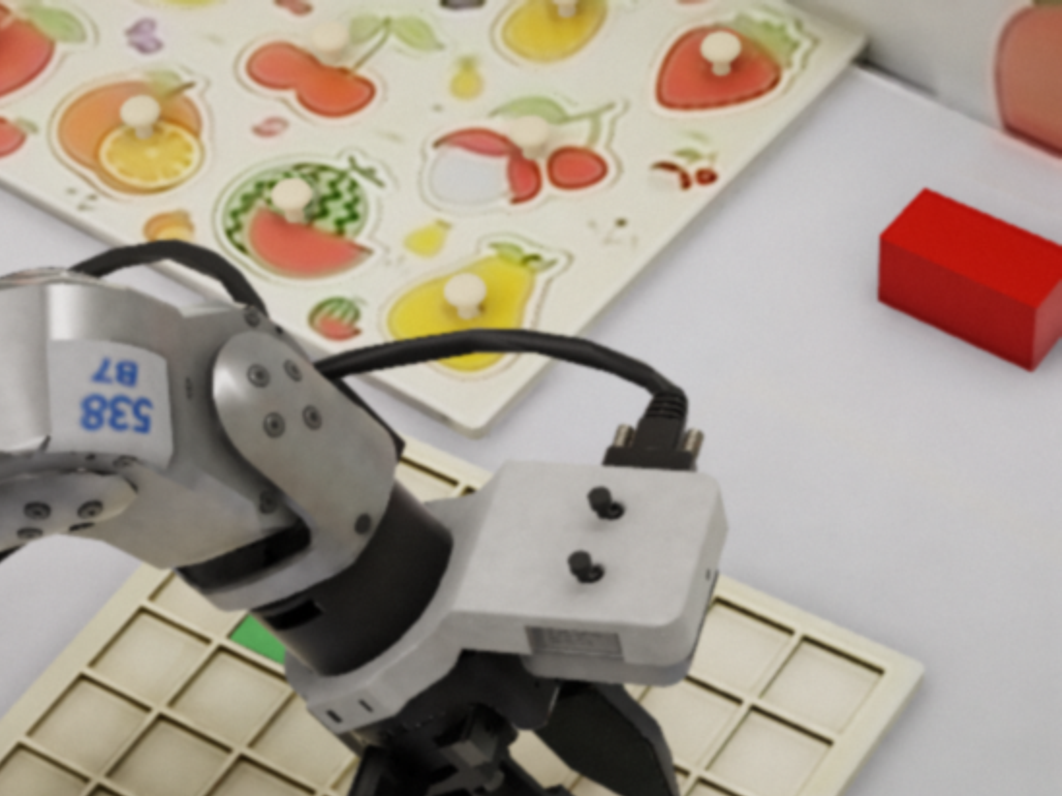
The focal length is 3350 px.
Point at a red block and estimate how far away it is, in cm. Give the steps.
Pixel: (1014, 285)
Edges: (948, 334), (1001, 219)
Apparent size = sqrt((1001 - 948)**2 + (334 - 219)**2) = 127 px
True size ~ 3.9 cm
Depth = focal length * true size / apparent size = 3350 * 3.9 / 127 = 102.9 cm
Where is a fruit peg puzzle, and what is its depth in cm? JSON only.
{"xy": [423, 235], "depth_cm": 108.2}
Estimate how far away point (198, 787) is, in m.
0.946
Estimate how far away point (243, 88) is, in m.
1.136
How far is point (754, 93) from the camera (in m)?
1.114
